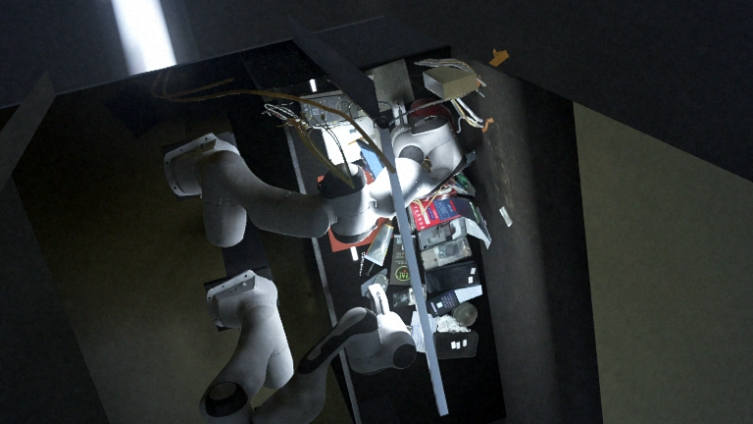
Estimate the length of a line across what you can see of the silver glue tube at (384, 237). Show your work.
Real size ≈ 14.9 cm
Opposite edges: (372, 262), (392, 223)
Size in pixels = √((392 - 372)² + (262 - 223)²) = 44 px
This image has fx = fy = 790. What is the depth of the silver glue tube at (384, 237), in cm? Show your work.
Distance = focal length · real size / size in pixels = 790 · 14.9 / 44 = 267.5 cm
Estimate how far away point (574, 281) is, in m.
1.977
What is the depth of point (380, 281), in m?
2.647
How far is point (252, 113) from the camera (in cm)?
312.1
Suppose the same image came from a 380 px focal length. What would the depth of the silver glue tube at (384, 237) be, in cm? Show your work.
Distance = focal length · real size / size in pixels = 380 · 14.9 / 44 = 128.7 cm
